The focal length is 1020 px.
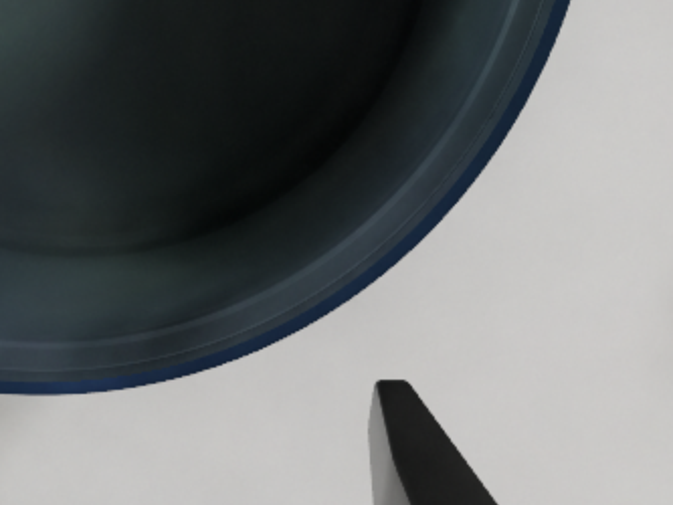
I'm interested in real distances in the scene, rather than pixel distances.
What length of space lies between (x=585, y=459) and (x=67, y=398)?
0.438 ft

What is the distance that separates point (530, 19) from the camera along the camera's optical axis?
16.8 centimetres

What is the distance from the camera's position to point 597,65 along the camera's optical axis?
0.252 m

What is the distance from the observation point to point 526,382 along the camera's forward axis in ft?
0.872

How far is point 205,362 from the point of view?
16.7cm

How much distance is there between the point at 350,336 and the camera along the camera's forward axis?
0.258m

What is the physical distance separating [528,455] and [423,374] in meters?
0.035

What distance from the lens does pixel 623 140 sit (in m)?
0.256

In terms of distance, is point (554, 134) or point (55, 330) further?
point (554, 134)

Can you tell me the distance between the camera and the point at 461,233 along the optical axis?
256 mm

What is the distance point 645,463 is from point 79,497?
146mm

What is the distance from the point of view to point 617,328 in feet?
0.871

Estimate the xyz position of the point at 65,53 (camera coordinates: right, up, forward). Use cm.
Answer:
(-6.3, 4.7, 23.4)

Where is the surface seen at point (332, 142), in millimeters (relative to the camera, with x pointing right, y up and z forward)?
(-1, 26, 241)

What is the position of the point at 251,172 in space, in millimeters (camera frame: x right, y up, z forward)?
(-20, 19, 244)

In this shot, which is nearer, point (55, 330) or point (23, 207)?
point (55, 330)

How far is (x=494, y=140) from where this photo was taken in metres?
0.165

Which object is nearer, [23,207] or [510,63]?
[510,63]

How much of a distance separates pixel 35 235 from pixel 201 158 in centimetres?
4.4

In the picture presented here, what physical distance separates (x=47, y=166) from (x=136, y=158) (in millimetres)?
21

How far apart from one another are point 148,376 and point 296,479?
10.7cm
